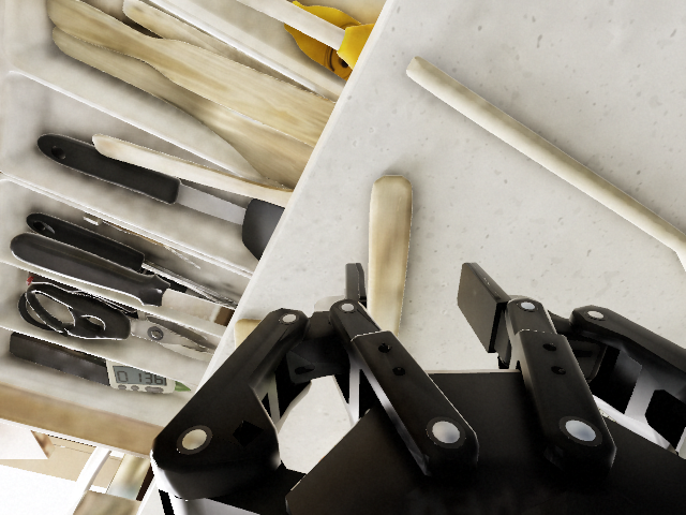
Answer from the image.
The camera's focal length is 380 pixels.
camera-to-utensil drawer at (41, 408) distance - 17.8 in
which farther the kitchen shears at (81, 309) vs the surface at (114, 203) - The kitchen shears at (81, 309)
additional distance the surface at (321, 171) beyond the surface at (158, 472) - 5.4 in
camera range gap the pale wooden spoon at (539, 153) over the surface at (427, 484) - 5.0 in
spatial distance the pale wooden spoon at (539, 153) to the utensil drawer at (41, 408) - 22.8 in
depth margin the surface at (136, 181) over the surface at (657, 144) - 5.8 in
